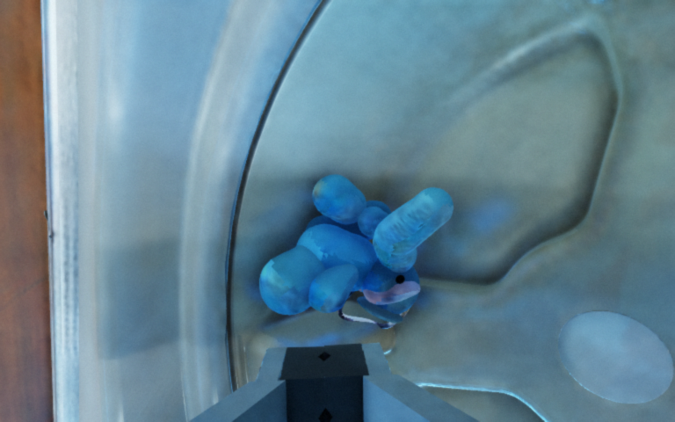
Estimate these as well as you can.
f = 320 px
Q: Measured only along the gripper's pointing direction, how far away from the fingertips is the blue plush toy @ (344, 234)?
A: 5.5 cm along the approach axis.
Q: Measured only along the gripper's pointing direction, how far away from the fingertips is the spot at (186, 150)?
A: 3.4 cm along the approach axis.
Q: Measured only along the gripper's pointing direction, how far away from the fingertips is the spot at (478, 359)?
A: 4.2 cm along the approach axis.
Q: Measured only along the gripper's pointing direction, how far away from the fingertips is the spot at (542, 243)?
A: 3.5 cm along the approach axis.
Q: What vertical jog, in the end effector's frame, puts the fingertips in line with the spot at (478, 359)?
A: It's 2.1 cm down in the gripper's frame.
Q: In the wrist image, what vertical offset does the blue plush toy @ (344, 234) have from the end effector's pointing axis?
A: Looks like 2.9 cm up.
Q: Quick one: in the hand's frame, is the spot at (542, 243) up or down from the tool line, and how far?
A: A correction of 2.7 cm up.
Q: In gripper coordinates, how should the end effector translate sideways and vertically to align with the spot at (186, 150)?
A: Move 4.9 cm left and 6.2 cm up.
